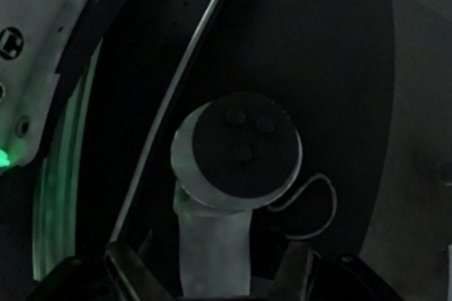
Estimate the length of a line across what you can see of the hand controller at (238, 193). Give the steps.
Actual size ≈ 6.5 cm
Edges: (174, 197), (285, 191)
Apparent size = √((285 - 174)² + (197 - 191)²) = 111 px
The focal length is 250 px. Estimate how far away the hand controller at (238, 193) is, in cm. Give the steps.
Depth = focal length × actual size / apparent size = 250 × 6.5 / 111 = 14.6 cm
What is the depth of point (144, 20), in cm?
18.8
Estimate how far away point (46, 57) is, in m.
0.141
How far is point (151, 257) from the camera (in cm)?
14.6
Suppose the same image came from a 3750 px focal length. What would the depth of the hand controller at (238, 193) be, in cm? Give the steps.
Depth = focal length × actual size / apparent size = 3750 × 6.5 / 111 = 219.6 cm
